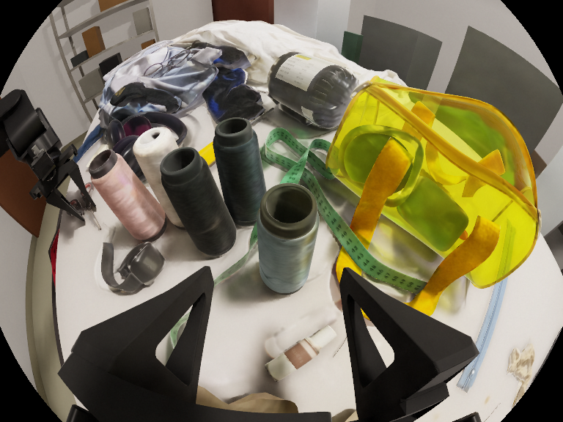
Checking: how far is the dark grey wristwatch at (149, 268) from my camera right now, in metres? 0.189 metres
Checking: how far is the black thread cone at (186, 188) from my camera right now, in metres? 0.135 metres
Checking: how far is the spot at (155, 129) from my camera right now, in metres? 0.155 metres
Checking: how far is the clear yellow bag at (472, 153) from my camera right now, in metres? 0.173 metres
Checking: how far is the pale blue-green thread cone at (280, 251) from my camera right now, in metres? 0.118 metres
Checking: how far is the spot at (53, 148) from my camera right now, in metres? 0.165 metres
